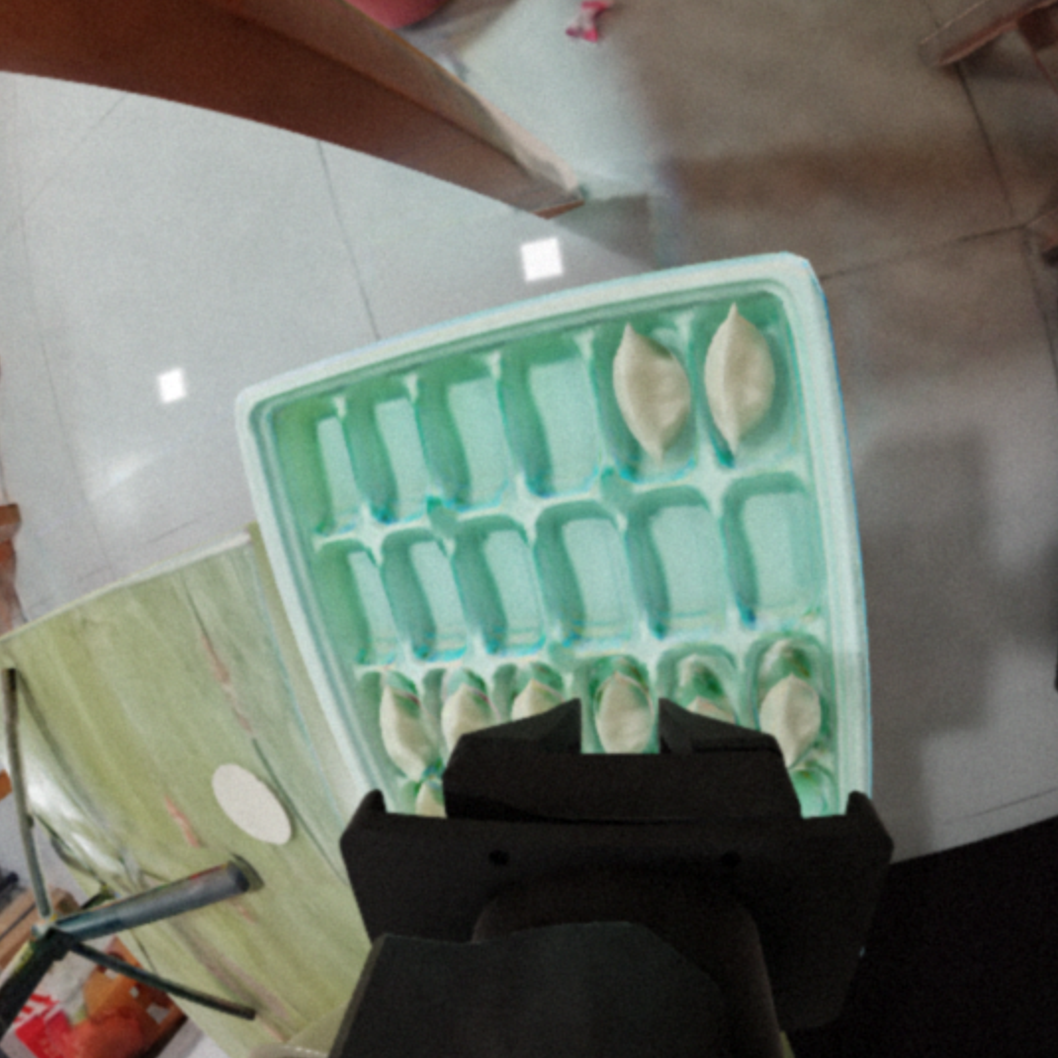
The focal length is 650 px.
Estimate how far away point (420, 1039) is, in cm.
6.3
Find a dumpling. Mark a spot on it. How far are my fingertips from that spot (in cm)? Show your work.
Where the fingertips would meet: at (619, 716), depth ≈ 20.6 cm
Dumpling: at (740, 394), depth ≈ 20.9 cm
Ahead = object depth - fingertip depth = 20.9 - 20.6 = 0.3 cm
Right of the fingertips ≈ 4.0 cm
Down from the fingertips ≈ -10.6 cm
Distance = √(ahead² + right² + down²) = √(0.3² + 4.0² + (-10.6)²) = 11.3 cm
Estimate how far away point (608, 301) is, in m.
0.202
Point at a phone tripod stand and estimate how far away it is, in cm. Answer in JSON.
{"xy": [178, 894], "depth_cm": 35.2}
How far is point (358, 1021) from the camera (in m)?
0.064
